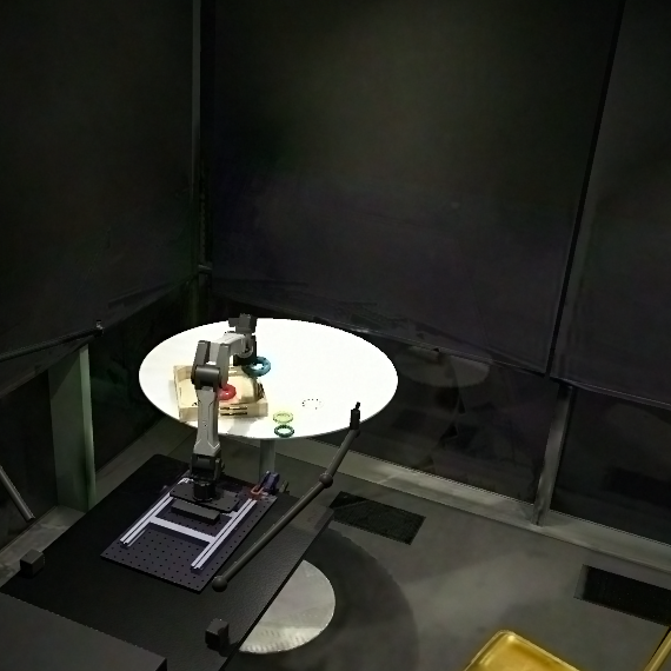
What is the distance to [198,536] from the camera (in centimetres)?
240.6

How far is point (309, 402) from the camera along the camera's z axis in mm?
2975

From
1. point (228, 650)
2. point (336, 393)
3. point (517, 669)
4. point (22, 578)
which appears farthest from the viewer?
point (336, 393)

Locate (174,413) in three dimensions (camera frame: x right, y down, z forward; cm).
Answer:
(-52.1, 25.5, 285.6)

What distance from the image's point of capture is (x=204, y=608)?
221.3 cm

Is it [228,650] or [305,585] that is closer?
[228,650]

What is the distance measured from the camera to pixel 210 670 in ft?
6.67

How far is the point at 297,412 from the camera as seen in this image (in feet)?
9.54

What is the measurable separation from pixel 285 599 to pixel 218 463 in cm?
131.8

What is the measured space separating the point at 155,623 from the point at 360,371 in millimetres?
1309

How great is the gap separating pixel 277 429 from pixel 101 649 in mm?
984

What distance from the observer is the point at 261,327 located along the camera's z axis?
11.487ft

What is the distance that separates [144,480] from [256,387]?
1.775 ft

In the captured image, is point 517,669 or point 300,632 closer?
point 517,669

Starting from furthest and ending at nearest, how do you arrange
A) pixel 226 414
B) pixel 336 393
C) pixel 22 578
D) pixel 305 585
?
1. pixel 305 585
2. pixel 336 393
3. pixel 226 414
4. pixel 22 578

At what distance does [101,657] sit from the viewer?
193.1 centimetres

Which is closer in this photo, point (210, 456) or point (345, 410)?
point (210, 456)

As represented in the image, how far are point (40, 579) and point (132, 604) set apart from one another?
261 mm

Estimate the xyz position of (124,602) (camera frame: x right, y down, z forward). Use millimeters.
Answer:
(-533, 673, 2213)

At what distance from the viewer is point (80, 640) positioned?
6.464 ft

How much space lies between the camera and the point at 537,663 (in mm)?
2486

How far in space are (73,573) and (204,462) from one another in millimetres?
456

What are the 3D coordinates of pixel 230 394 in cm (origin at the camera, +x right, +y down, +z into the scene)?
(-35.2, 19.9, 294.1)
